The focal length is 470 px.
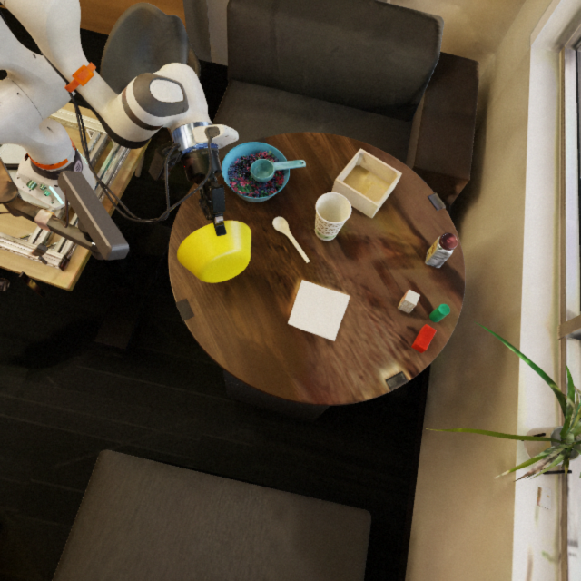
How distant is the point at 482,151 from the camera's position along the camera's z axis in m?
2.177

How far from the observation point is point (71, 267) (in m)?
1.354

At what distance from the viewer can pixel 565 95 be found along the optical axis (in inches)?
69.35

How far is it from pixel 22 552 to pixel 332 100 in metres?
2.278

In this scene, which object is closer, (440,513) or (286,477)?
(440,513)

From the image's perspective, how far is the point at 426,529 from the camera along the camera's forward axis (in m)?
1.714

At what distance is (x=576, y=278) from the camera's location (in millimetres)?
1451

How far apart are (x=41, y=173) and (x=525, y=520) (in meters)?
1.556

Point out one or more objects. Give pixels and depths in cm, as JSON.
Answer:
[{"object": "white paper cup", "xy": [329, 205], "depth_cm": 118.1}, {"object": "yellow bowl", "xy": [207, 249], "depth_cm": 97.4}, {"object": "potted green plant", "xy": [552, 441], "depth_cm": 112.3}, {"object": "rectangular block", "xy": [424, 332], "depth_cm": 111.5}, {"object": "white napkin", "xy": [327, 309], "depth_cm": 114.1}, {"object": "blue bowl", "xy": [232, 154], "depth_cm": 122.4}]

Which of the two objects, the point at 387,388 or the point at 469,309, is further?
the point at 469,309

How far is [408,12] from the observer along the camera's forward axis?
79.15 inches

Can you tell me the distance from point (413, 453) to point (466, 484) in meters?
0.554

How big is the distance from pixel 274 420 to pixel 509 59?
76.26 inches

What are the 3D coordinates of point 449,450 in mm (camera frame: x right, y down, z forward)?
(573, 576, 1686)

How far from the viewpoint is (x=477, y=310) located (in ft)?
5.792

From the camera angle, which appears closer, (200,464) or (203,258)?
(203,258)

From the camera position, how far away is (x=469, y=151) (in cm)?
196.9

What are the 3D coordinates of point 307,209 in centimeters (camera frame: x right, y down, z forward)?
(4.5, -21.6, 124.7)
